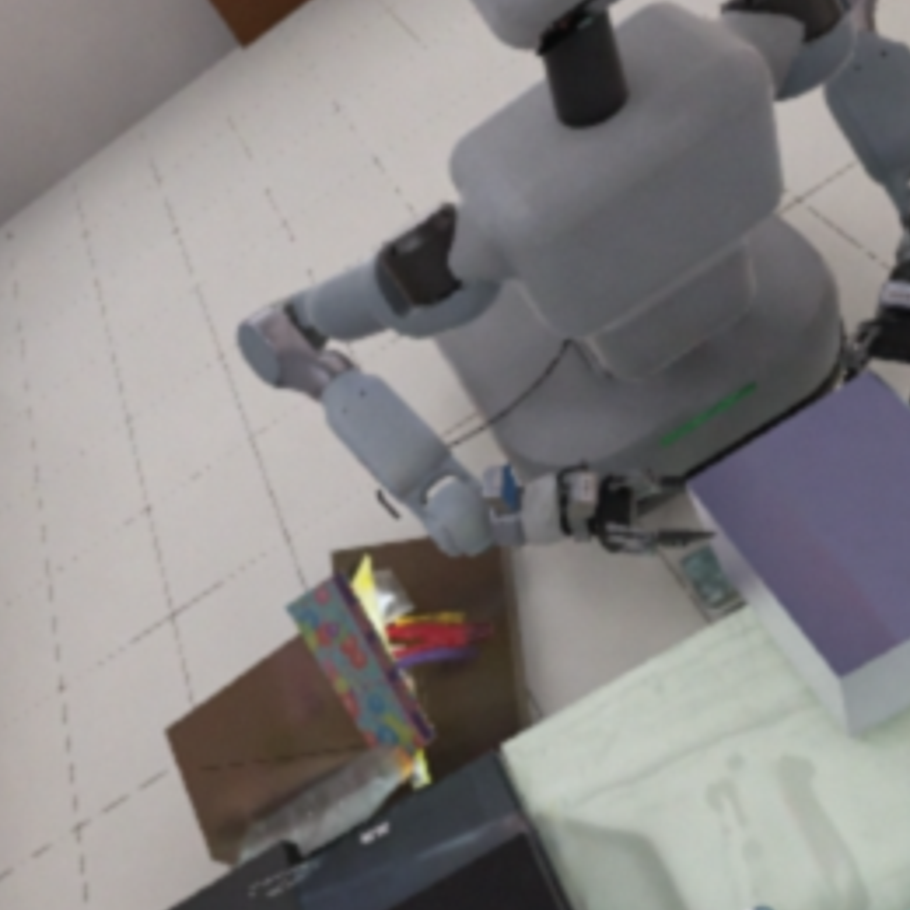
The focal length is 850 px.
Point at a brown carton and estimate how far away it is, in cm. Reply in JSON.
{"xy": [295, 712], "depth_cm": 132.7}
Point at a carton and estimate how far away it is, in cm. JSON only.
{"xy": [841, 565], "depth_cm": 79.9}
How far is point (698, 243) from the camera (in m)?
0.898
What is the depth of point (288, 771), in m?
1.281
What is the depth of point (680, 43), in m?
0.820
